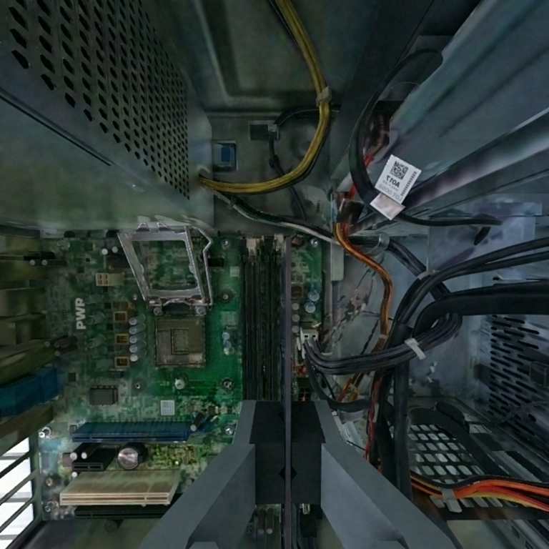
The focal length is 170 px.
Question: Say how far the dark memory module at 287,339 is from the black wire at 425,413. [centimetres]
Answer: Approx. 14 cm.

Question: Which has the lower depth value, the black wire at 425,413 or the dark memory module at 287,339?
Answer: The dark memory module.

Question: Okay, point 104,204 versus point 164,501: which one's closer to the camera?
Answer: Point 104,204.

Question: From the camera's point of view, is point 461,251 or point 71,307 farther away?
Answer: Point 71,307.

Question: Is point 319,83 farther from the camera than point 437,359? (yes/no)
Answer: No.

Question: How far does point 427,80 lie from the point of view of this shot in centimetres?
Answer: Approx. 6 cm.

